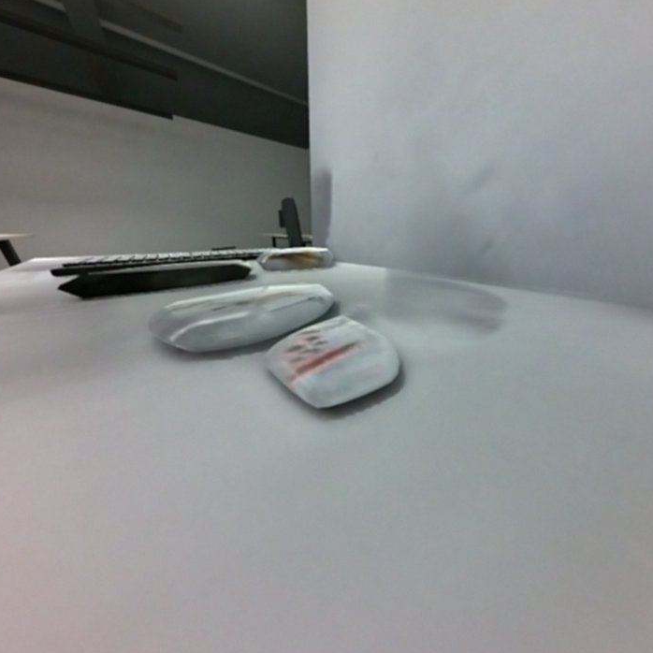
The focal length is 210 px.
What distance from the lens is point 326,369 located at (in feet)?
0.37

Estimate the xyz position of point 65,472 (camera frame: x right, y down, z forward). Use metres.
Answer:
(-0.091, 0.051, 0.077)

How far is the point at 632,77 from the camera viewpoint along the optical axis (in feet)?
0.76

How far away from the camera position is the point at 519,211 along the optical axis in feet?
1.07

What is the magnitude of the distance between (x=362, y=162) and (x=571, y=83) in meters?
0.31

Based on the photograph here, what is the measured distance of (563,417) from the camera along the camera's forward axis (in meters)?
0.10

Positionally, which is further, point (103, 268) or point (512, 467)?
point (103, 268)

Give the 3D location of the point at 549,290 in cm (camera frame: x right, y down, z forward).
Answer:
(34.9, -5.6, 31.3)

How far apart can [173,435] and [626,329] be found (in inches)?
14.05

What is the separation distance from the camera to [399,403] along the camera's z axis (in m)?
0.10

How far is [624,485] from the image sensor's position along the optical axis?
0.229ft

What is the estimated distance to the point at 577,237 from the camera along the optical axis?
0.29 m

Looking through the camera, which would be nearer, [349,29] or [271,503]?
[271,503]

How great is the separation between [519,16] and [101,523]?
0.61 m

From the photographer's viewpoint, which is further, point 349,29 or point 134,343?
point 349,29

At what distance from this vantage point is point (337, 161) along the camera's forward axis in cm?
49.0

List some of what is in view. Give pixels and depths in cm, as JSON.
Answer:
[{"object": "long black pointed slab", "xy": [160, 279], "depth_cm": 28.9}, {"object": "white wrapper", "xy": [296, 308], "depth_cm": 17.9}, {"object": "small packet", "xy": [336, 355], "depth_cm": 12.4}, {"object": "white packet", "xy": [316, 257], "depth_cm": 46.7}]

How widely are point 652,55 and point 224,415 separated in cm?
55.2
